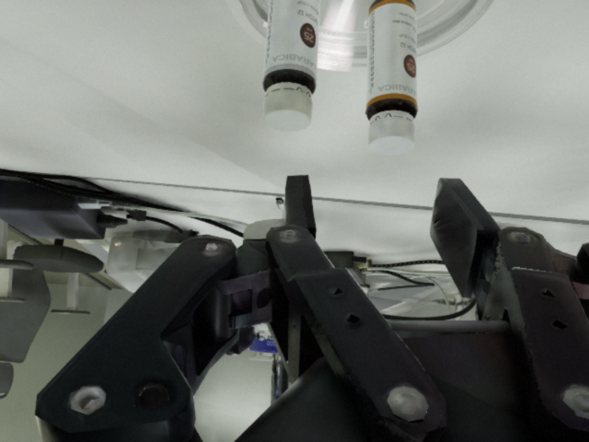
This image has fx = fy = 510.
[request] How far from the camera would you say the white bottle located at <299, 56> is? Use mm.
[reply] It's roughly 222 mm from the lens.
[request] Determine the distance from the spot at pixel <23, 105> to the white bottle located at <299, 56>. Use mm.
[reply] The distance is about 276 mm.
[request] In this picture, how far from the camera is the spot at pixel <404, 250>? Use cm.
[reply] Looks like 78.2 cm.
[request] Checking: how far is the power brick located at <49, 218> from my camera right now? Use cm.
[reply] The power brick located at <49, 218> sits about 58.7 cm away.
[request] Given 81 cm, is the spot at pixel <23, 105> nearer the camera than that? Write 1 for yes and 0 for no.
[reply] 1
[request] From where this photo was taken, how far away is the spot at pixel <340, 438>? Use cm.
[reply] 7.6 cm.
